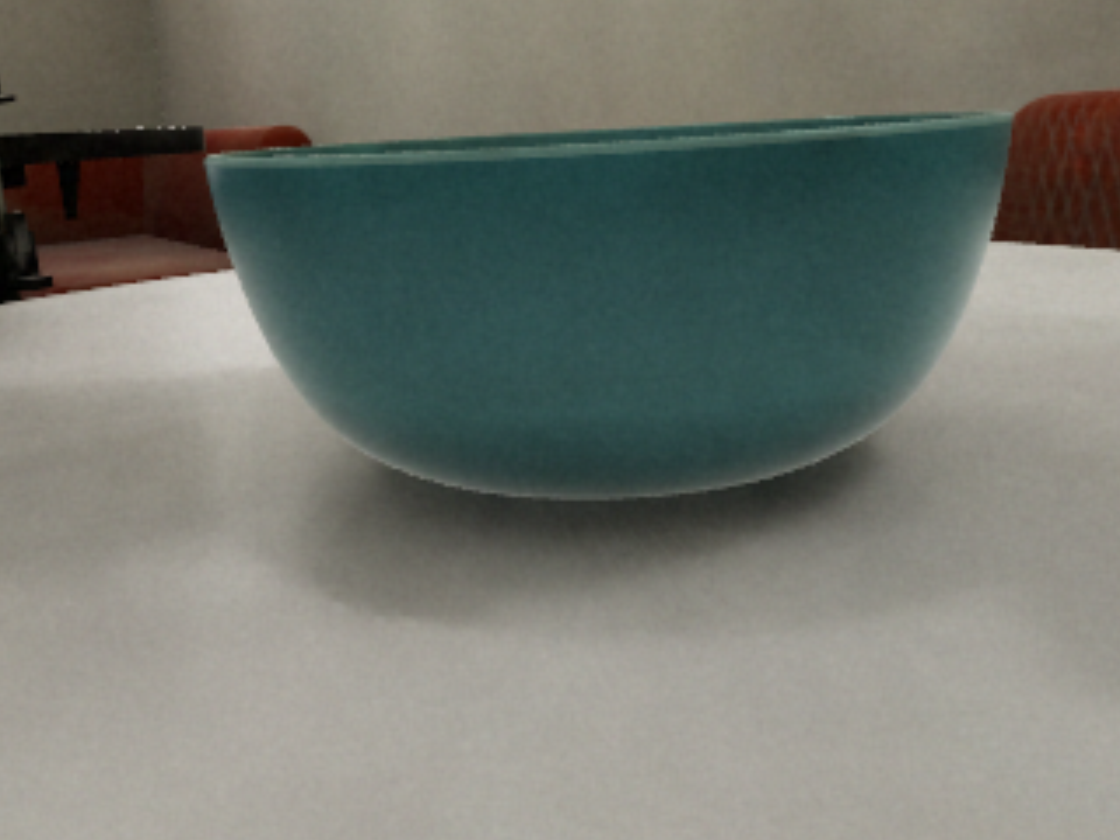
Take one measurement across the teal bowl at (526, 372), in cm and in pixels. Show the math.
Physical size ≈ 13.1 cm
Edges: (262, 332), (972, 294)
Size in pixels = sqrt((972 - 262)^2 + (332 - 294)^2) = 711 px
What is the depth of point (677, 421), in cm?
18.9
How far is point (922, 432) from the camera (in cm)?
25.2
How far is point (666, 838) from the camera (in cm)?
11.7
